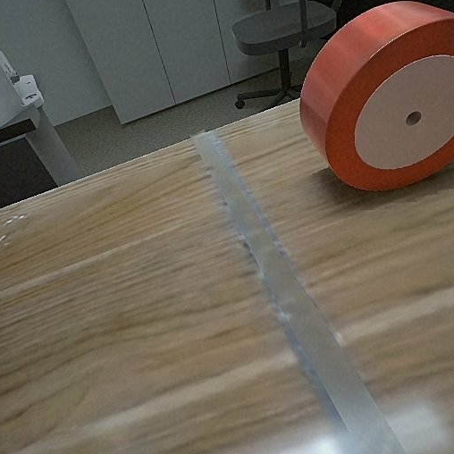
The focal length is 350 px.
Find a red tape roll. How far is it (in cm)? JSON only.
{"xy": [407, 74], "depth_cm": 16.4}
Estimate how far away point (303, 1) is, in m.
1.418
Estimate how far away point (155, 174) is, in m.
0.292
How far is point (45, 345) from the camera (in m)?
0.196
